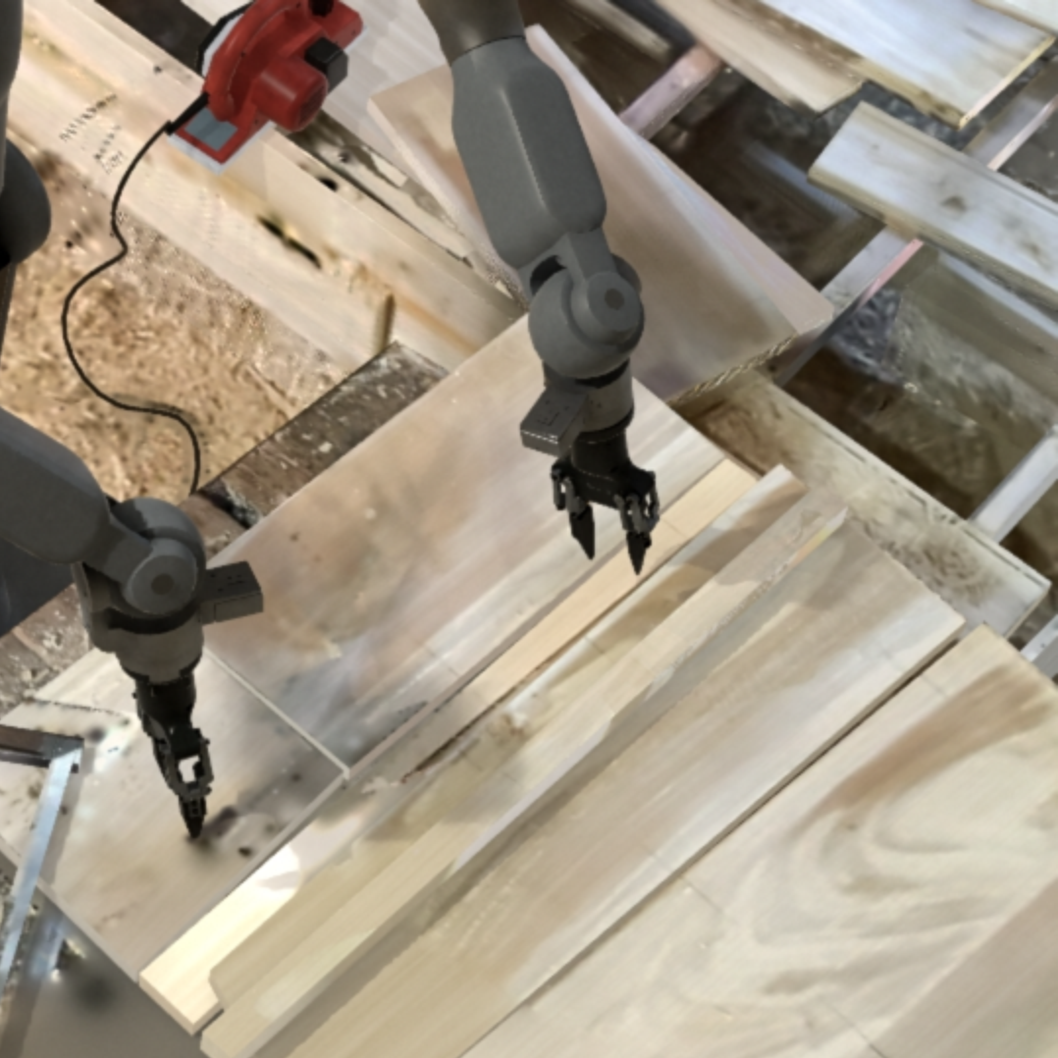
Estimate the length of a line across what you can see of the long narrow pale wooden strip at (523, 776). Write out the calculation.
Real size ≈ 4.1 cm
Opposite edges: (508, 759), (539, 794)
Size in the image = √((539 - 508)² + (794 - 759)²) = 47 px
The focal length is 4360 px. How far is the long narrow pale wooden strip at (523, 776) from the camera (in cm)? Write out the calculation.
Distance from the camera = focal length × real size / size in the image = 4360 × 4.1 / 47 = 380.3 cm
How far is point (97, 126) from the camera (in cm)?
503.8
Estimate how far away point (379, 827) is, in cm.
377.1
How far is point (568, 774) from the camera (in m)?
3.823
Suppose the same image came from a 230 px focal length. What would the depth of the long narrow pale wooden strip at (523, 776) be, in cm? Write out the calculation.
Distance from the camera = focal length × real size / size in the image = 230 × 4.1 / 47 = 20.1 cm
